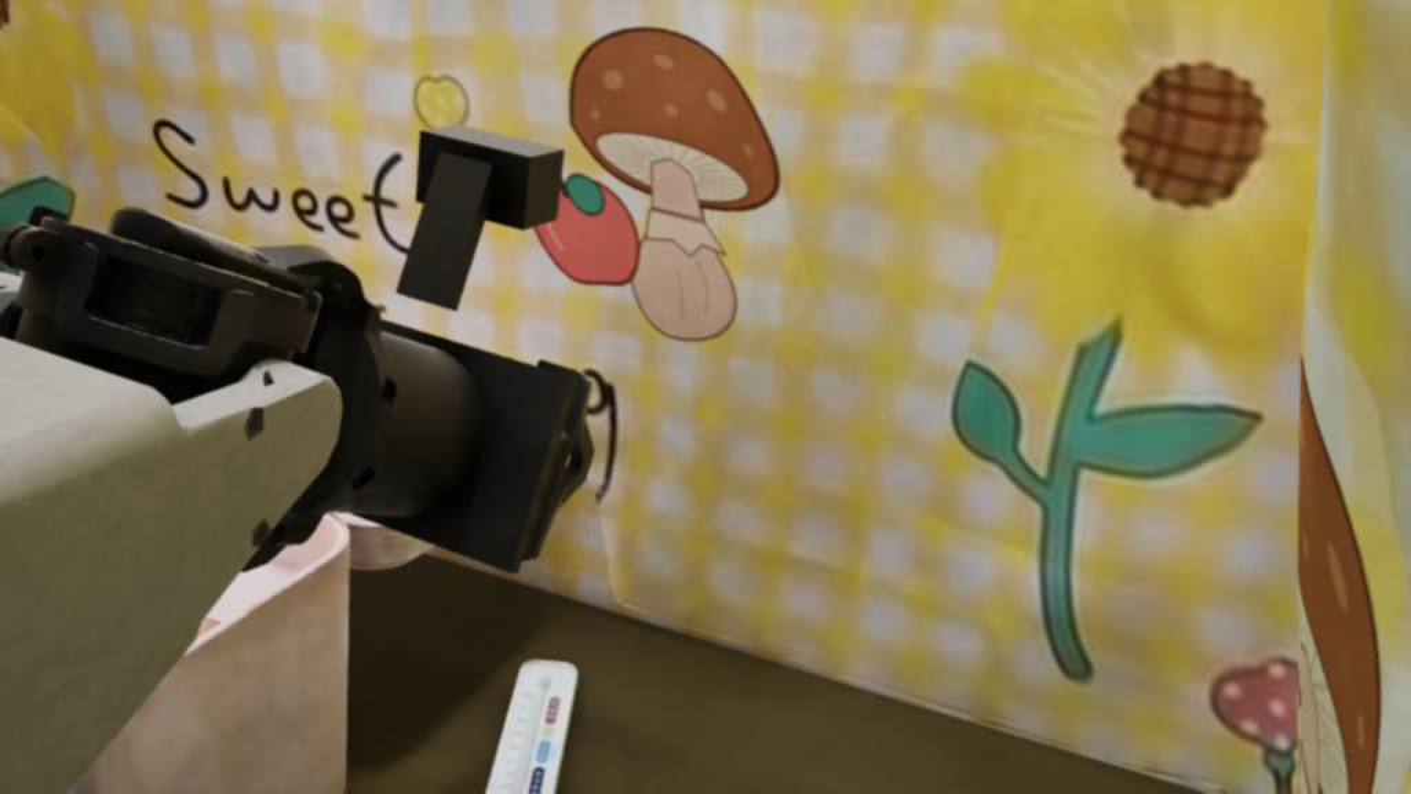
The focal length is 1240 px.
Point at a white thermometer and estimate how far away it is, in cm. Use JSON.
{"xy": [529, 739], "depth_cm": 57.9}
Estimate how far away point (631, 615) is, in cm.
70.4
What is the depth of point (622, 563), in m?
0.68
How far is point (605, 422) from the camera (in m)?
0.66
